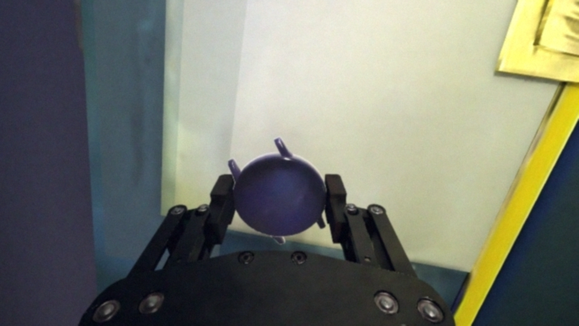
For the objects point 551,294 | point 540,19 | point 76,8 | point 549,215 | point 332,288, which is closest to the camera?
point 332,288

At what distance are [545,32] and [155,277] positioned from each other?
0.836ft

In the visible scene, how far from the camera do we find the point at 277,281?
6.3 cm

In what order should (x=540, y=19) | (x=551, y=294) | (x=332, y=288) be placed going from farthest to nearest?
(x=551, y=294), (x=540, y=19), (x=332, y=288)

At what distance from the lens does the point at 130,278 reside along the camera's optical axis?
6.4cm

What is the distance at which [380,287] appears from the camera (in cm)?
6.2

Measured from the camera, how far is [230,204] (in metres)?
0.111

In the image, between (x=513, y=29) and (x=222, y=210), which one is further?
(x=513, y=29)

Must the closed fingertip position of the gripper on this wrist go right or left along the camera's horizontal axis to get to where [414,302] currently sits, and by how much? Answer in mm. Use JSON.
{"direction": "right", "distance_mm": 37}

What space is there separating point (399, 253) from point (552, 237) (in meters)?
0.246

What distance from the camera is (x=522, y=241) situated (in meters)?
0.211

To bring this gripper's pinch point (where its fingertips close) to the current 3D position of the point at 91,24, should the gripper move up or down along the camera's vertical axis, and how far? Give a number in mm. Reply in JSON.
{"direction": "up", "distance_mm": 120}

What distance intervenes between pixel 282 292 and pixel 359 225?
4.1 centimetres

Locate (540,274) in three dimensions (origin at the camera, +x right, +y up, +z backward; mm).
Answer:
(240, -107, -219)

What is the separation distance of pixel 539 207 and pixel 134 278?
0.975ft

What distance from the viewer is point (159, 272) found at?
0.066 m

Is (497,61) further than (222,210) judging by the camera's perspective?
Yes

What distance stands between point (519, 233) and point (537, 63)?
0.147 meters

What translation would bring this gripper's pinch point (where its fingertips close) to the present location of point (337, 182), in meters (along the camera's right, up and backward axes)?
(0.029, 0.006, 0.007)

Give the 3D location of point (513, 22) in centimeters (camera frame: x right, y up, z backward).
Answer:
(15.3, 9.6, -15.6)

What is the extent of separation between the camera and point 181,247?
7.8 centimetres

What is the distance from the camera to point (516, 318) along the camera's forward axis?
0.768ft

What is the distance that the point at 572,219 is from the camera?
0.666ft

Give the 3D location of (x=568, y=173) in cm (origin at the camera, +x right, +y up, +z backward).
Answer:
(23.5, -0.9, -19.3)

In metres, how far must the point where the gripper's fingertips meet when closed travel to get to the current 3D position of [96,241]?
0.220

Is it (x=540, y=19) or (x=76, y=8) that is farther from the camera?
(x=76, y=8)

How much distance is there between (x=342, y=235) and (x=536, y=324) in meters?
0.301
